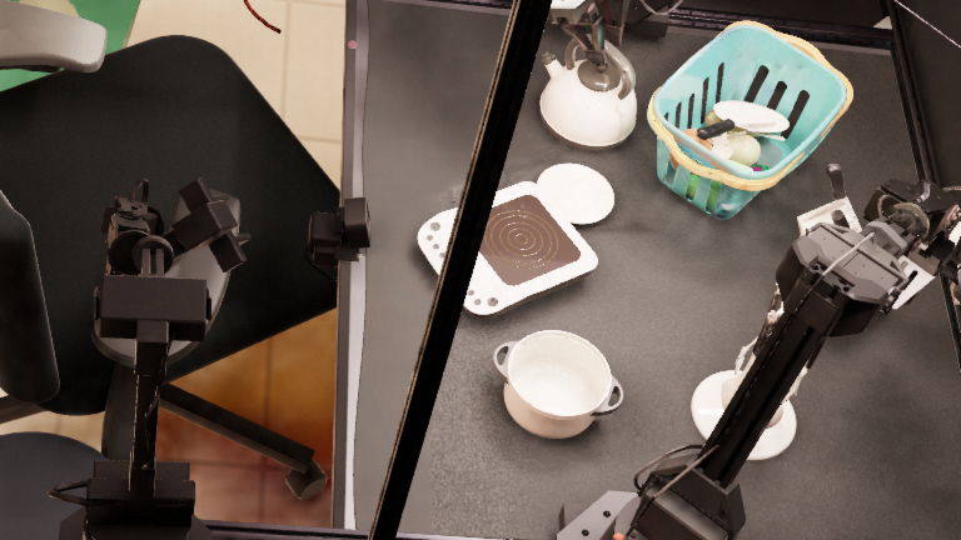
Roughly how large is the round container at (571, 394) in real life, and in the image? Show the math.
Actual span ≈ 12.2 cm
Opposite edges: (505, 401), (607, 365)
Span in pixels = √((607 − 505)² + (401 − 365)²) = 108 px
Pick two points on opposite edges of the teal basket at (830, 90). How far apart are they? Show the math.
Actual span ≈ 26.3 cm
Opposite edges: (668, 187), (811, 45)
Span in pixels = √((811 − 668)² + (187 − 45)²) = 202 px
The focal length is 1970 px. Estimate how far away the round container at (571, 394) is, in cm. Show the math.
Distance = focal length × actual span / span in pixels = 1970 × 12.2 / 108 = 222.5 cm
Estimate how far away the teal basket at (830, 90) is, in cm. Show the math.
Distance = focal length × actual span / span in pixels = 1970 × 26.3 / 202 = 256.5 cm
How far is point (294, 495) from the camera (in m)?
2.991
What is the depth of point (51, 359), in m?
2.297
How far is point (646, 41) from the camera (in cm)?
263.6
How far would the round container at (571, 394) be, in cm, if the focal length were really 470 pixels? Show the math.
Distance = focal length × actual span / span in pixels = 470 × 12.2 / 108 = 53.1 cm
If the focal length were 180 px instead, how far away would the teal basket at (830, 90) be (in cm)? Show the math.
Distance = focal length × actual span / span in pixels = 180 × 26.3 / 202 = 23.4 cm
